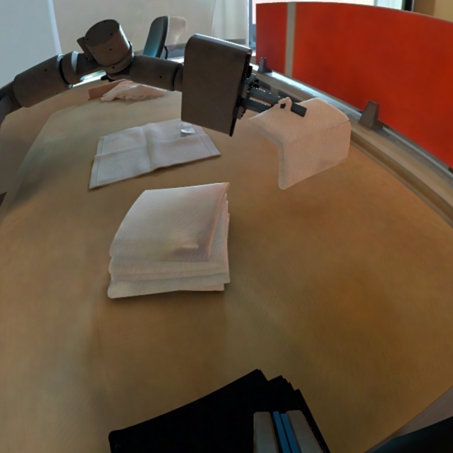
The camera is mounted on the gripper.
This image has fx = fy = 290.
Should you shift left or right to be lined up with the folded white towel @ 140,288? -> left
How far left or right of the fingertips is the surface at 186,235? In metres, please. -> 0.080 metres to the left
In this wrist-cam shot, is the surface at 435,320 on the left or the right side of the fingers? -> right
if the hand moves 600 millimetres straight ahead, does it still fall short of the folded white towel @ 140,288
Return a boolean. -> false
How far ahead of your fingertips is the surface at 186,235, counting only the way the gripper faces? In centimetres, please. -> 24.0 centimetres
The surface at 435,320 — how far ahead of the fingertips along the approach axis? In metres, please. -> 0.238 metres
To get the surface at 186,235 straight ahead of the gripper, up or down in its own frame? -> up
